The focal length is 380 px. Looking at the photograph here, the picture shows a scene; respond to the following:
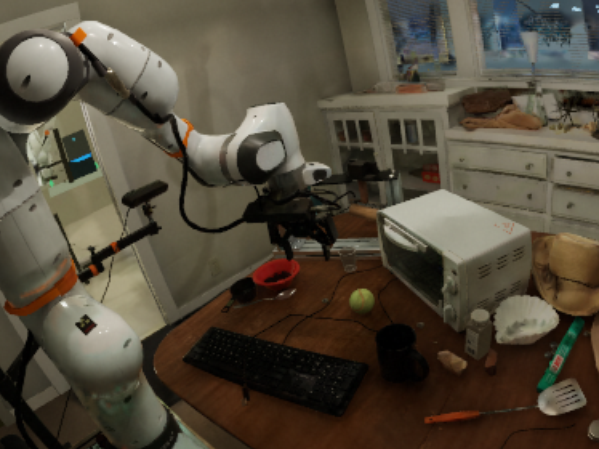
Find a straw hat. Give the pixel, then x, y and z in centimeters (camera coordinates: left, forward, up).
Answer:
(558, 265), at (-62.2, 76.7, -9.5)

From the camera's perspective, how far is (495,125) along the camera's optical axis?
6.618 ft

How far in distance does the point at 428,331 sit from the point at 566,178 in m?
1.511

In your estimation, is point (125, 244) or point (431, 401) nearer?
point (431, 401)

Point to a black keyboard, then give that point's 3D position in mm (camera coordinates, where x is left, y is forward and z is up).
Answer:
[306, 379], at (-15, 764, -328)

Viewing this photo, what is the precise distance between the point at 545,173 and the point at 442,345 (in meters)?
1.583

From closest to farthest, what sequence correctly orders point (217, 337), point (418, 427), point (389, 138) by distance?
point (418, 427), point (217, 337), point (389, 138)

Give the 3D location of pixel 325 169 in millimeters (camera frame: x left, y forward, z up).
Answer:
(-52, 746, 109)

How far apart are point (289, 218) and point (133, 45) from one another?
390mm

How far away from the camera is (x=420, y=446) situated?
0.565 m

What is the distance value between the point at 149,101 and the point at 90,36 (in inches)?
4.74

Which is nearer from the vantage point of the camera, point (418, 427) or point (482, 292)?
point (418, 427)

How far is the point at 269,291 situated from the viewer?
3.759 ft

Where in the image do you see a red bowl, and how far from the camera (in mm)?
[268, 275], 1194 mm

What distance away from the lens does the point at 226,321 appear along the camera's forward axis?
1.045 meters

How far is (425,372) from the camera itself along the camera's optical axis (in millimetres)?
656

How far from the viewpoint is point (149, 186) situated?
1.062m

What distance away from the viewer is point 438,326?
837 mm

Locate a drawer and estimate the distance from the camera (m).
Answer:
(470,159), 2.154 m

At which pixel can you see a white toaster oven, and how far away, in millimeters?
(438,238), 810 millimeters

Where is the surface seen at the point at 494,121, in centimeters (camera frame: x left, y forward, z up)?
(-115.7, 201.2, 62.3)

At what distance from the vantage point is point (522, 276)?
77.4 cm
